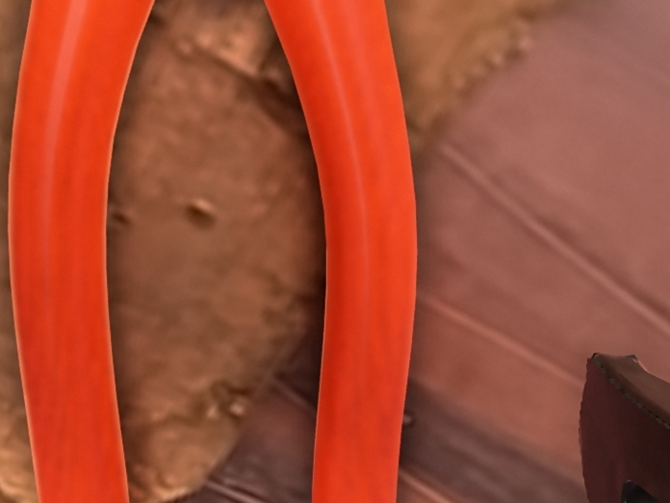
the orange handled wire cutters at column 55, row 260 left/right of gripper ... Left.
Image-frame vertical shift to point the gripper at the orange handled wire cutters at column 55, row 260 ... Up.
